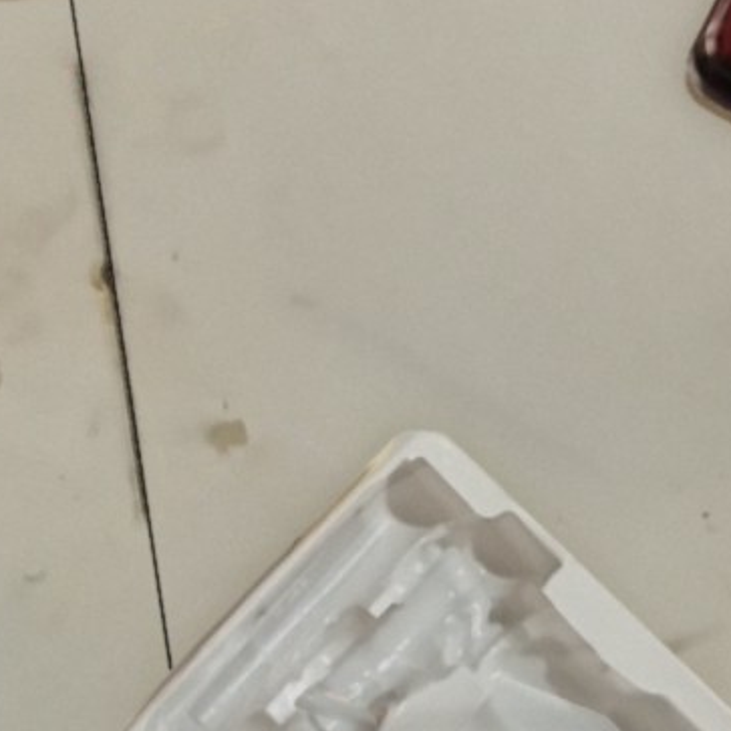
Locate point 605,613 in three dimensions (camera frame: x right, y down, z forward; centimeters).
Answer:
(7.8, 8.2, 17.3)

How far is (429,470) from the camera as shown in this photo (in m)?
0.19

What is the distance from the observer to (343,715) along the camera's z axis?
0.565ft

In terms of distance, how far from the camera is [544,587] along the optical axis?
6.81 inches

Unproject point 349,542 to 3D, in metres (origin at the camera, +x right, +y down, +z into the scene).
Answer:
(-0.006, 0.066, 0.192)

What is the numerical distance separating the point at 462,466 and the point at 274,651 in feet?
0.31

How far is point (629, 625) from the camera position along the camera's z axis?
0.566 ft

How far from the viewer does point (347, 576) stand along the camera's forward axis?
0.622 ft

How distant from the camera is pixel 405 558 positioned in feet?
0.59

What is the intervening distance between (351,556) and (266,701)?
0.06 meters

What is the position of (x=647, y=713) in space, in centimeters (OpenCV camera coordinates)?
(9.8, 12.1, 17.7)

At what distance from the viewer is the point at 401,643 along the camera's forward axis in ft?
0.61

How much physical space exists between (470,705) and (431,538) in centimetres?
5.9

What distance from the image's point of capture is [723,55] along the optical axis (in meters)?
0.23

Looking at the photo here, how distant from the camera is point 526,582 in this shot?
18.3 cm
